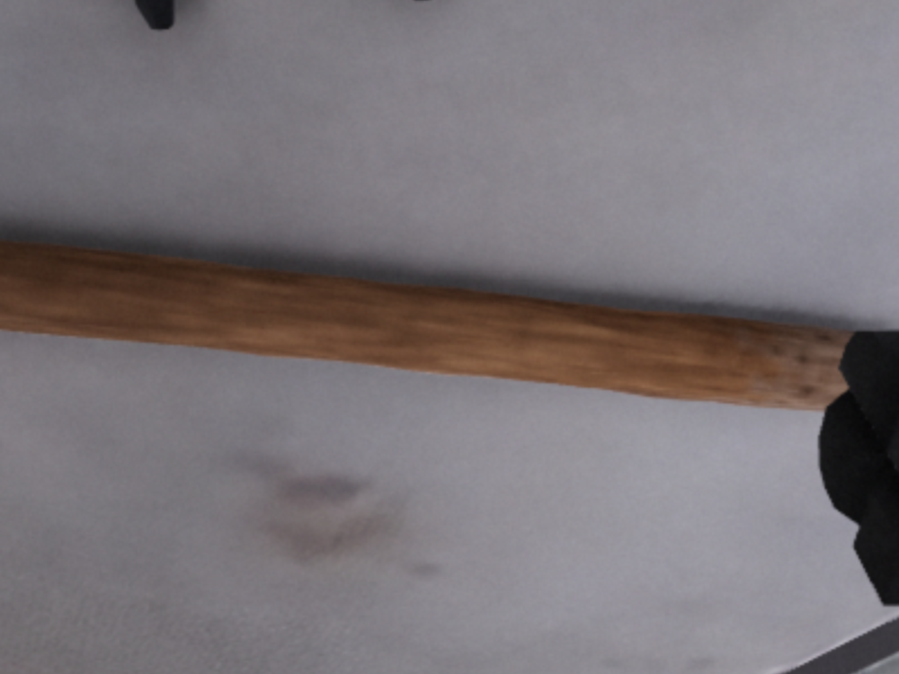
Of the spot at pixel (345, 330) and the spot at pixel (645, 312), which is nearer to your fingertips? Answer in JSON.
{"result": "spot at pixel (345, 330)"}
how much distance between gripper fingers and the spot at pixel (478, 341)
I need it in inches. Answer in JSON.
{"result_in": 6.9}
